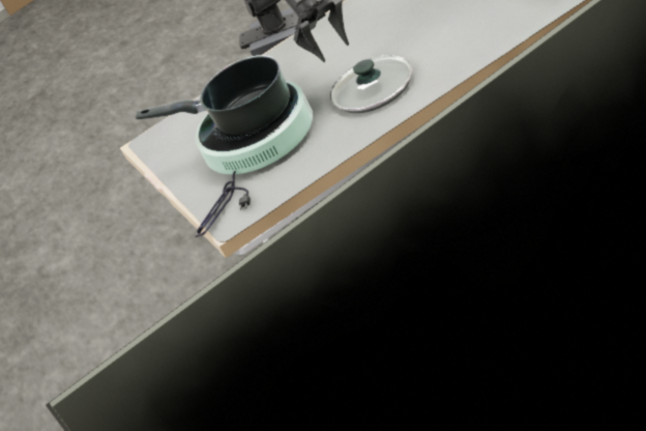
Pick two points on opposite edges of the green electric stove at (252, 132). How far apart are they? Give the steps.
Actual size ~ 26.8 cm
Opposite edges: (202, 154), (311, 107)
Size in the image = sqrt((311 - 202)**2 + (154 - 107)**2) = 119 px
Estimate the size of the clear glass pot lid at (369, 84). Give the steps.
Actual size ~ 19.7 cm
Opposite edges: (332, 103), (410, 64)
Size in the image = sqrt((410 - 332)**2 + (103 - 64)**2) = 87 px
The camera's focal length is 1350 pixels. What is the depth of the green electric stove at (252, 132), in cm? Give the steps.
Depth = focal length * actual size / size in the image = 1350 * 26.8 / 119 = 304.0 cm
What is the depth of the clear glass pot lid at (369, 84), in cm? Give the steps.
Depth = focal length * actual size / size in the image = 1350 * 19.7 / 87 = 305.7 cm
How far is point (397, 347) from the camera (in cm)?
205.9
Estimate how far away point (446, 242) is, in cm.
203.6
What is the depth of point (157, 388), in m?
1.881
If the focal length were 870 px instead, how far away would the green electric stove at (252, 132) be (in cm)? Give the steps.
Depth = focal length * actual size / size in the image = 870 * 26.8 / 119 = 195.9 cm
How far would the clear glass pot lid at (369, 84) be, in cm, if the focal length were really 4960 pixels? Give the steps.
Depth = focal length * actual size / size in the image = 4960 * 19.7 / 87 = 1123.1 cm
